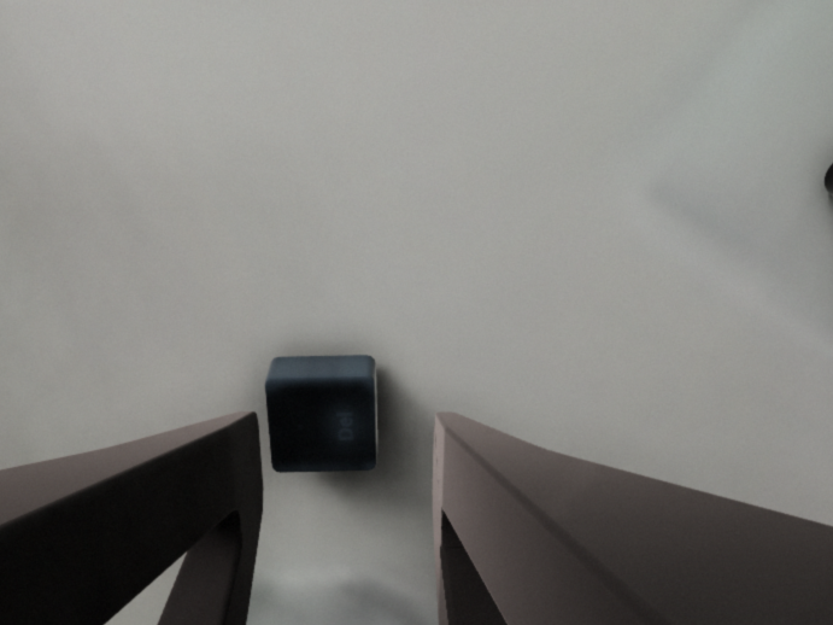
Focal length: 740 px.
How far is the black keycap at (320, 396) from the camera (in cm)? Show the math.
True span ≈ 1.7 cm
Edge pixels: (319, 356), (322, 471)
Apparent span = √((322 − 319)² + (471 − 356)²) = 115 px
Depth = focal length × true span ÷ apparent span = 740 × 1.7 ÷ 115 = 10.9 cm
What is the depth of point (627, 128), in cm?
10.2
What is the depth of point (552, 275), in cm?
10.9
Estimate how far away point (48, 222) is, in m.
0.105
